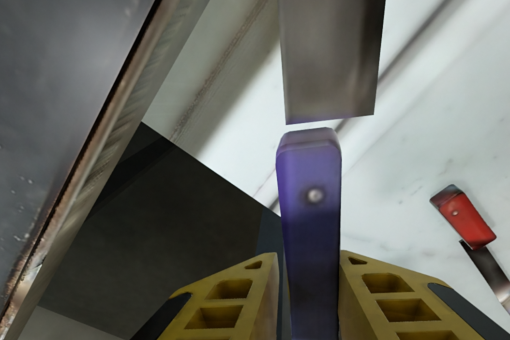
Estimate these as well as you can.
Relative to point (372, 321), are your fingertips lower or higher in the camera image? Higher
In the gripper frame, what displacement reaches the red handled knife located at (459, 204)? 14.8 centimeters to the right, 4.9 centimeters down and 11.6 centimeters forward
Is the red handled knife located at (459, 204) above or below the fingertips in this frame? Above
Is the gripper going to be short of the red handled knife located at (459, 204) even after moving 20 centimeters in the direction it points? No
